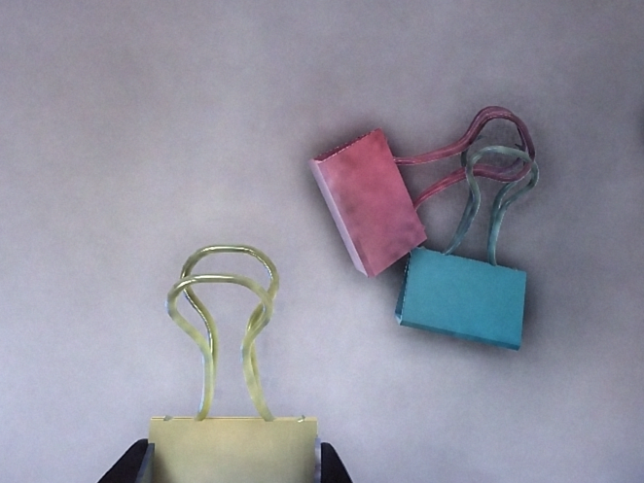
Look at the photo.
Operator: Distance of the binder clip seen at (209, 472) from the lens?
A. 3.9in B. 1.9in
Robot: A.
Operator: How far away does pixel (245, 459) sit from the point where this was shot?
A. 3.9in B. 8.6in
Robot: A.
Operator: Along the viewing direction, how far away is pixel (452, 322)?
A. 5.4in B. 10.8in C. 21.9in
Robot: A.
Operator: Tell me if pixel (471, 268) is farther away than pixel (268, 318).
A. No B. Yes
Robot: B.
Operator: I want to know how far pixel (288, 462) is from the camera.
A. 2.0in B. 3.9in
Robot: B.
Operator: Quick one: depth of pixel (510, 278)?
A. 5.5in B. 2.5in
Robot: A.
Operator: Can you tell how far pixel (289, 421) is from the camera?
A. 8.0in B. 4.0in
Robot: B.
